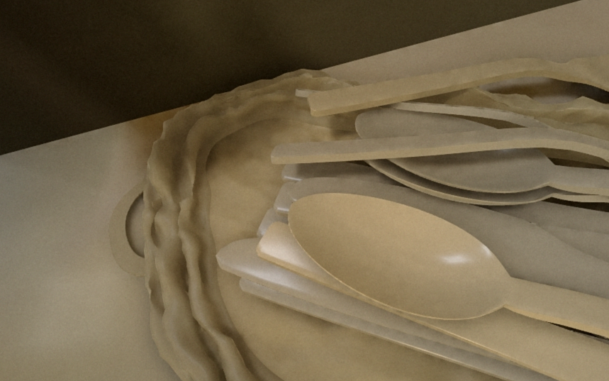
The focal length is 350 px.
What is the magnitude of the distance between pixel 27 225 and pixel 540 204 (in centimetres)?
18.8

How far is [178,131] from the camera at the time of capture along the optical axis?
14.0 cm

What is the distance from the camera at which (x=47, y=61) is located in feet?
0.48

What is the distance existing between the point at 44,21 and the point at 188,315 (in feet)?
0.41

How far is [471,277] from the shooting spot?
83 mm

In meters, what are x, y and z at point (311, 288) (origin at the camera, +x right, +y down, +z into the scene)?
(0.002, 0.027, 0.095)

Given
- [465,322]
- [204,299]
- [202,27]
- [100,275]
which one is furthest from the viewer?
[202,27]

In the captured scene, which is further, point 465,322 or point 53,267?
point 53,267

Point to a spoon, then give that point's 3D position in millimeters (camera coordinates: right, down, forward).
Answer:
(441, 277), at (33, 21, 86)

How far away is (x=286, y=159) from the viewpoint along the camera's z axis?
100 millimetres

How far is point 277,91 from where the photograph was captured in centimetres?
14.4

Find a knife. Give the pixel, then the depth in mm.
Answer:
[284, 280], 98 mm

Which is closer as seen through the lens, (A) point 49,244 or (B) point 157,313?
(B) point 157,313

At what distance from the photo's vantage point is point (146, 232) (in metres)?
0.12

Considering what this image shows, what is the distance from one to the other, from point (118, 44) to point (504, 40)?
0.16 m

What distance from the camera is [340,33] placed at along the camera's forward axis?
0.513 feet

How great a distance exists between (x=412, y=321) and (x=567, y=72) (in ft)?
0.31

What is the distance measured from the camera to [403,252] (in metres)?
0.09

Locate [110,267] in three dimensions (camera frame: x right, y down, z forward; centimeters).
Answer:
(-7.0, 2.8, 12.5)
